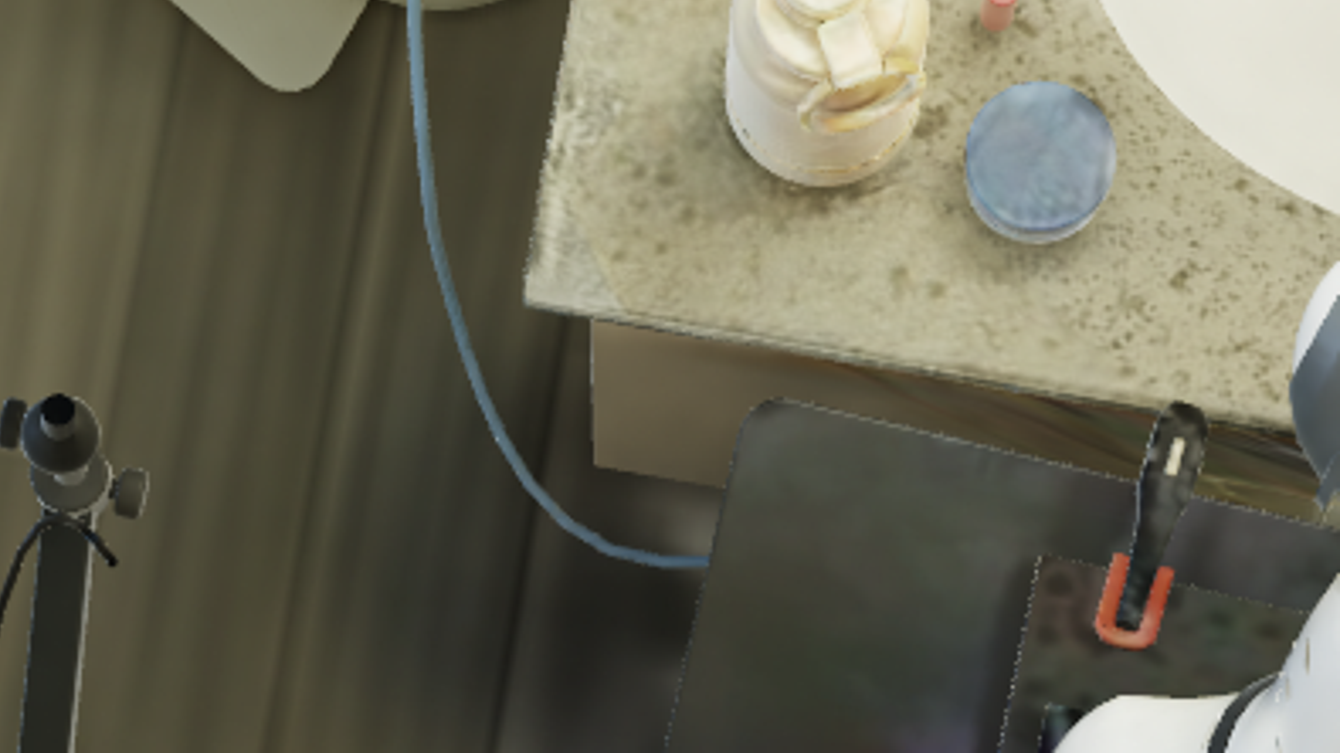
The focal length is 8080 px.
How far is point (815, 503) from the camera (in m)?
3.818
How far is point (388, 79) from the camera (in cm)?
473.6
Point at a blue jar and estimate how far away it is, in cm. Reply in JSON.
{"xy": [1032, 133], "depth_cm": 379.0}
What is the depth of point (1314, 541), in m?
3.797
